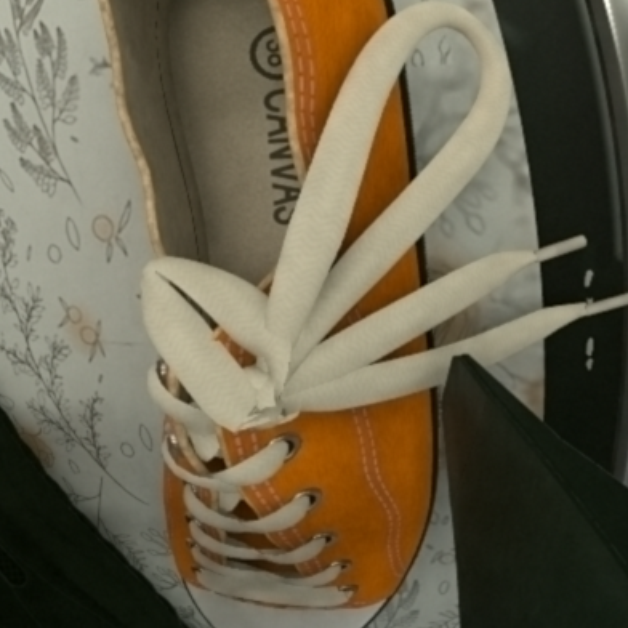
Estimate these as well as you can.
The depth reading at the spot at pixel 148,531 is 8.1 in.
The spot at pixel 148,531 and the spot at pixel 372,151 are 7.0 in apart.
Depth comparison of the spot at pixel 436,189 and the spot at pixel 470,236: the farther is the spot at pixel 470,236.
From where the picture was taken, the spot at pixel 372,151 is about 4.1 in away.
